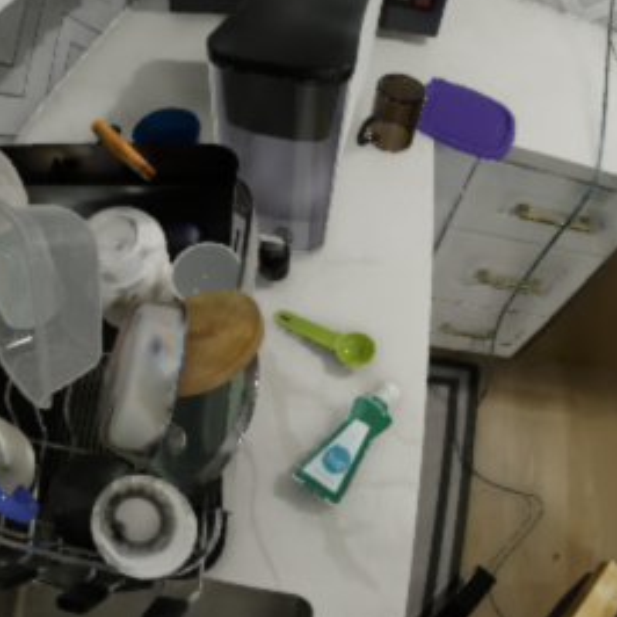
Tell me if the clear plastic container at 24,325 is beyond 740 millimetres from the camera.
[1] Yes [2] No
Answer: [2]
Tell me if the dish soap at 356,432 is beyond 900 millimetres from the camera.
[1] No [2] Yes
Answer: [1]
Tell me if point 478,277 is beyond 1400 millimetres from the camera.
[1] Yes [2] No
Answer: [2]
